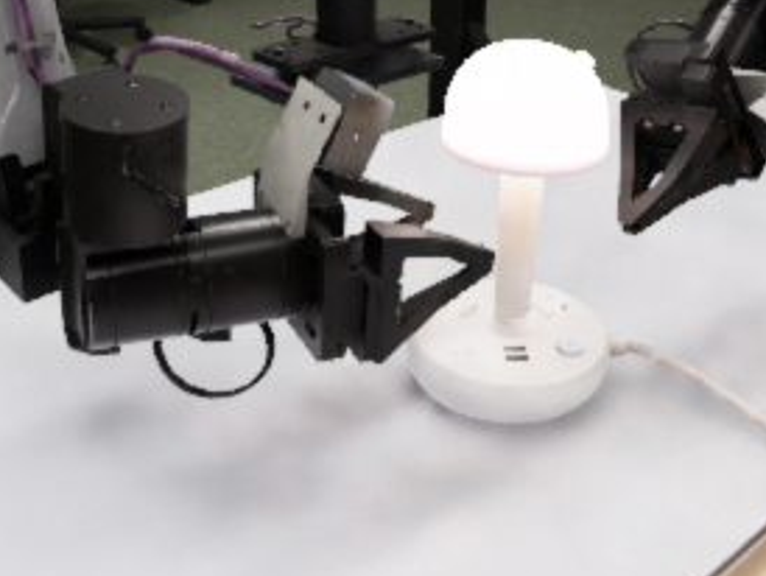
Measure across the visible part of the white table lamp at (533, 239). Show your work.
Real size ≈ 19.8 cm
Opposite edges: (503, 421), (565, 47)
Apparent size = √((565 − 503)² + (421 − 47)²) = 379 px
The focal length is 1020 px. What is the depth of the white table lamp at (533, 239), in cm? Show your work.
Distance = focal length × real size / apparent size = 1020 × 19.8 / 379 = 53.3 cm
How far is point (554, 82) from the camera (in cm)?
47.3
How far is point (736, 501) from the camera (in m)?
0.47
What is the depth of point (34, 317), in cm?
65.7
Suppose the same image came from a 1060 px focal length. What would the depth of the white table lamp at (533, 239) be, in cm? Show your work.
Distance = focal length × real size / apparent size = 1060 × 19.8 / 379 = 55.4 cm
